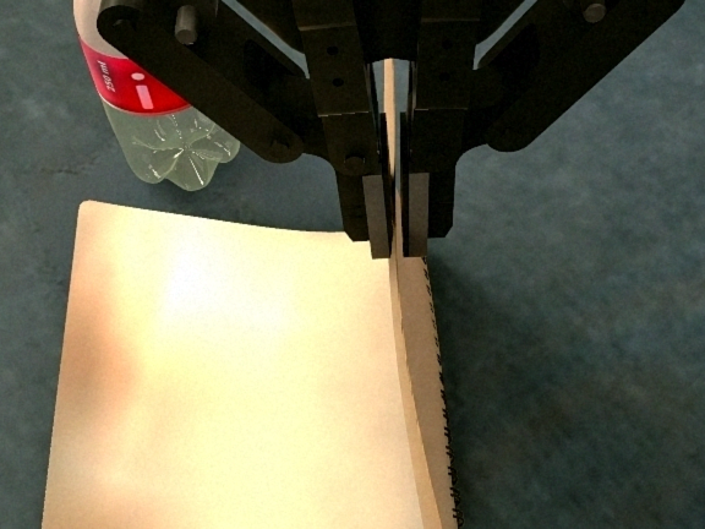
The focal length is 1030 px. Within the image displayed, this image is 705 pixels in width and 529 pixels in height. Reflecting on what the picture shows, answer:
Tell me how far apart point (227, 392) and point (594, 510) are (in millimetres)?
142

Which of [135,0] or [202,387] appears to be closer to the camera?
[135,0]

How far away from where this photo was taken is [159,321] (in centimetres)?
39.9

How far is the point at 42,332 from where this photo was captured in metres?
0.439

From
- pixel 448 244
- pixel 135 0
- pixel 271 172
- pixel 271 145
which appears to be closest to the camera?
pixel 135 0

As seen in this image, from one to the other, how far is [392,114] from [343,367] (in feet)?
0.426

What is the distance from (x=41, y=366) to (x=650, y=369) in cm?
24.9

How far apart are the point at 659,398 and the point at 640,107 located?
15.8 centimetres

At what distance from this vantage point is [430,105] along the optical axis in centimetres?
23.2

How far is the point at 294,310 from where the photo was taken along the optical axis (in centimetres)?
41.4

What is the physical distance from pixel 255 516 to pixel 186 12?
0.650 ft

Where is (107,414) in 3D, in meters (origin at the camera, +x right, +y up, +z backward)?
(-0.088, -0.054, -0.372)

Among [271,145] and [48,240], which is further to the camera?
[48,240]

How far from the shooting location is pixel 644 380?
1.333 feet

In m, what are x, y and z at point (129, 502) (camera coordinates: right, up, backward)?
(-0.077, -0.082, -0.356)

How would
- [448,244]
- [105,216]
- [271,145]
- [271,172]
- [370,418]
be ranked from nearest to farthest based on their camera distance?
[271,145], [370,418], [105,216], [448,244], [271,172]

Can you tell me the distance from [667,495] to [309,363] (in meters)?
0.142

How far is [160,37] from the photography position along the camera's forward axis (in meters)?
0.222

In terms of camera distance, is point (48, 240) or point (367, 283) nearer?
point (367, 283)

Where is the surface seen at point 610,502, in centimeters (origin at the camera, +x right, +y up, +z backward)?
(9.5, -8.7, -37.7)

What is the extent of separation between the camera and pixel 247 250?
42.7cm

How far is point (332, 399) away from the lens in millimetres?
391

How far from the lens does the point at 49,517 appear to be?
34.5 centimetres
